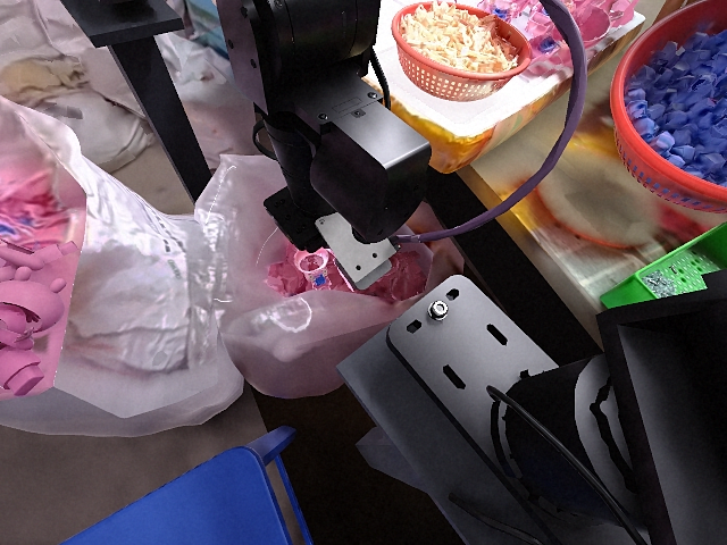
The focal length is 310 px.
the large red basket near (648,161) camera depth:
27.2 centimeters
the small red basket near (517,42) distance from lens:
32.1 centimeters
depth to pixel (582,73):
17.0 centimeters
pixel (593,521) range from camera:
13.9 centimeters
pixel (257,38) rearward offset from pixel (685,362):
3.6 centimeters
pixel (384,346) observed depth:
20.8 centimeters
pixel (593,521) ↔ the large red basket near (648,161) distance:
28.8 centimeters
